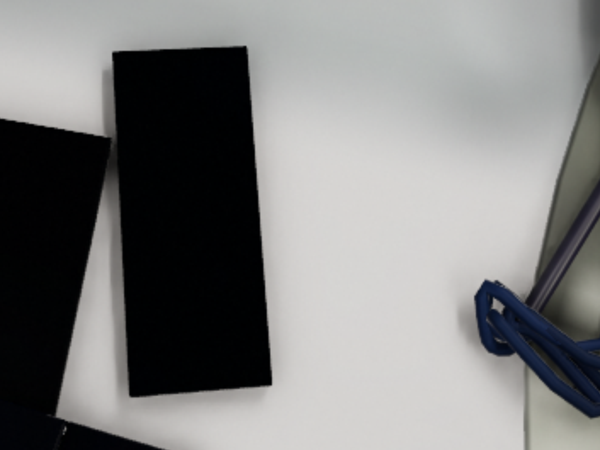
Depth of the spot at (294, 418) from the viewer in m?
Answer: 0.217
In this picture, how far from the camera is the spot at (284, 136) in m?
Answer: 0.229
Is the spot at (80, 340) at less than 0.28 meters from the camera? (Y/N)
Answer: Y.
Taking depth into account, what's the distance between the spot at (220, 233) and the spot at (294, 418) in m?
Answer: 0.041
